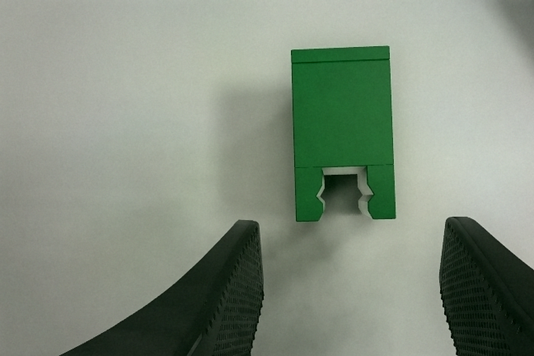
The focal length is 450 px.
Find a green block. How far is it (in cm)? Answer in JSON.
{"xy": [354, 138], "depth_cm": 12.7}
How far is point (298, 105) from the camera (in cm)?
12.8
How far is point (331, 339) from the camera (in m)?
0.169
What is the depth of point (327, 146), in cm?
12.7
